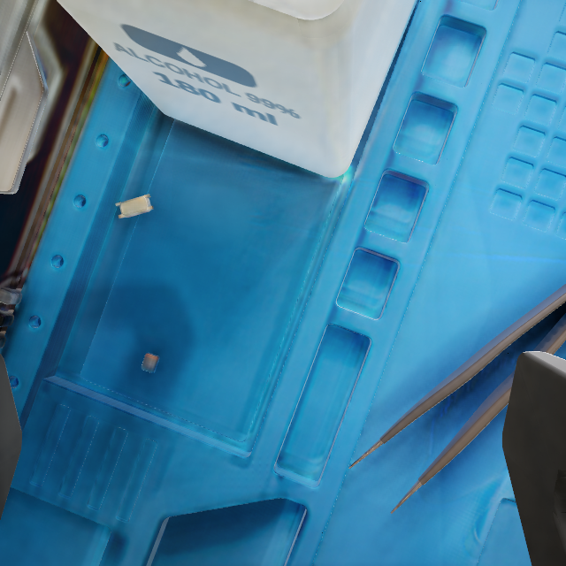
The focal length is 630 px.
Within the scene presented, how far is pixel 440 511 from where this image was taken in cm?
14.8

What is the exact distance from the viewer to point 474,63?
0.15 m

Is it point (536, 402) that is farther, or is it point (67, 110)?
point (67, 110)

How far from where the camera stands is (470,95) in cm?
14.7

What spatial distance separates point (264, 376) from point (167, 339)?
0.084 ft

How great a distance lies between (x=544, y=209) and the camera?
14.9cm

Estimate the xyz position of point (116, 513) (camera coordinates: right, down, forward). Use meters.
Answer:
(-0.039, 0.055, 0.150)

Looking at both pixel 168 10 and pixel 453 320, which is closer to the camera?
pixel 168 10

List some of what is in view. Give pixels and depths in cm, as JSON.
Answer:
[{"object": "small beige connector", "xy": [140, 202], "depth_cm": 15.4}, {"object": "tweezers", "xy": [497, 348], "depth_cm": 13.8}]

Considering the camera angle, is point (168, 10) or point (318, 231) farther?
point (318, 231)

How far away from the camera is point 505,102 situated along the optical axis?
15.1 centimetres

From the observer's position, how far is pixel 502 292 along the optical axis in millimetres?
149

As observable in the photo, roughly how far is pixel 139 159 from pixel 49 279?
0.04 m

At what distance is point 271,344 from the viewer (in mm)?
153

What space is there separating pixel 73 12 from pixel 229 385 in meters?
0.09

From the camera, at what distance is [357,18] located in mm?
75

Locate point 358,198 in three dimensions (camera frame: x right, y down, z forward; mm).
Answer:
(18, -20, 148)
